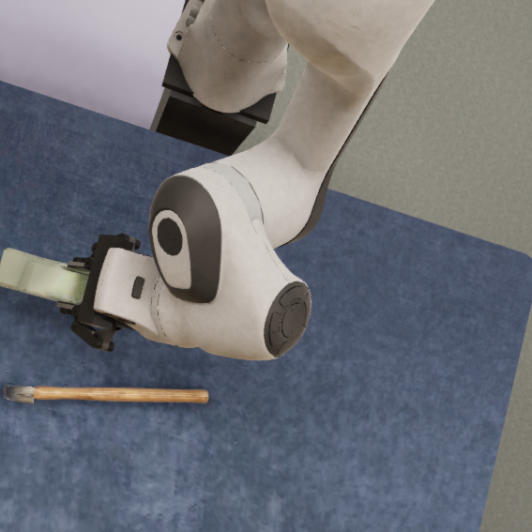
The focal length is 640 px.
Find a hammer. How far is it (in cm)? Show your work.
Position in the image: (19, 391)
Opposite edges: (2, 392), (208, 399)
Size in the image = √((208 − 2)² + (399 − 392)²) = 206 px
True size ≈ 29.2 cm
Distance = focal length × true size / size in the image = 640 × 29.2 / 206 = 90.7 cm
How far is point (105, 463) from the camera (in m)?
0.960
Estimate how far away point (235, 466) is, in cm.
100.4
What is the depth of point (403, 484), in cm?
106.7
